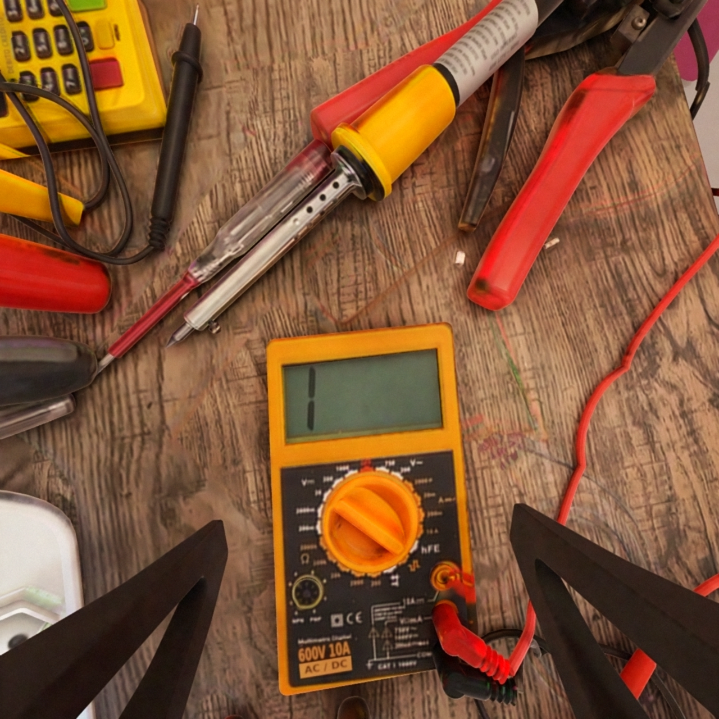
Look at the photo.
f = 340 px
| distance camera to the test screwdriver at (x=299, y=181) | 142 millimeters. |
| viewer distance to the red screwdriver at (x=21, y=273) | 117 millimeters. |
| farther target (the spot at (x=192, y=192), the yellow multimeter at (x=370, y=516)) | The spot at (x=192, y=192). |
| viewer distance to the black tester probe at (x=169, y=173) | 149 millimeters. |
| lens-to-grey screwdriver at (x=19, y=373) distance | 118 millimeters. |
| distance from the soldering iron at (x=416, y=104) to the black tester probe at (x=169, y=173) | 106 millimeters. |
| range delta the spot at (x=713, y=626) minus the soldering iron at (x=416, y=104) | -74 millimeters. |
